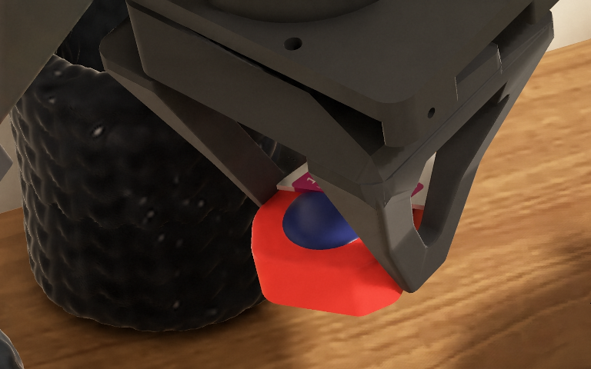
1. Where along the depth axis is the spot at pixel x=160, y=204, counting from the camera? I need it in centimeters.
Roughly 60.0 cm.
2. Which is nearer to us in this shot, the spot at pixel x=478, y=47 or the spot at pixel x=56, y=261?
The spot at pixel x=478, y=47 is nearer.
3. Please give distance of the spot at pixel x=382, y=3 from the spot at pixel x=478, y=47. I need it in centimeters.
I'd say 2.3 cm.
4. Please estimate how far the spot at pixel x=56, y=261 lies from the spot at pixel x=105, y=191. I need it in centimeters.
About 3.9 cm apart.
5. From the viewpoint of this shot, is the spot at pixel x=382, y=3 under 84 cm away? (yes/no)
Yes
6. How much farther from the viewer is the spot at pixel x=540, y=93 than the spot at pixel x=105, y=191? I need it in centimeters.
Around 10.4 cm deeper.
